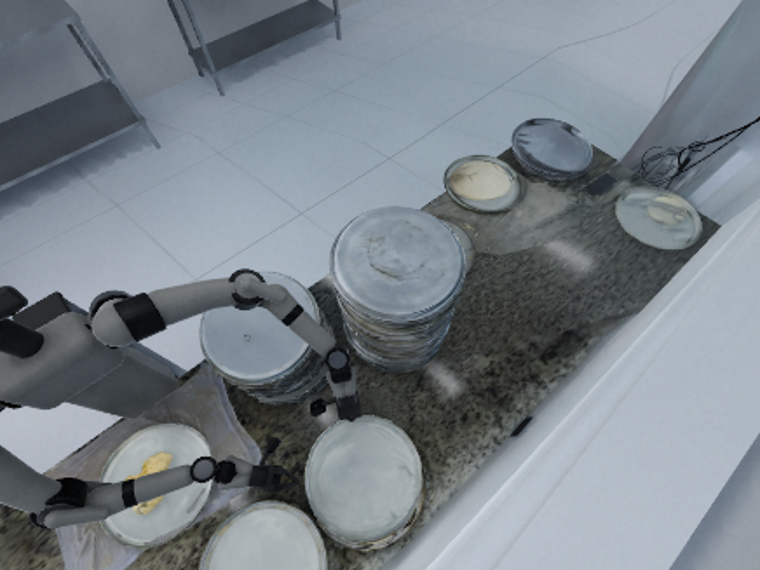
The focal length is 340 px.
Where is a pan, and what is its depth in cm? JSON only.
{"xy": [515, 176], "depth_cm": 155.8}
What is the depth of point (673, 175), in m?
1.46
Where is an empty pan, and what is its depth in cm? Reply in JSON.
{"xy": [548, 142], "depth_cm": 156.0}
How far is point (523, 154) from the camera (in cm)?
152.6
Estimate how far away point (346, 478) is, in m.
1.02
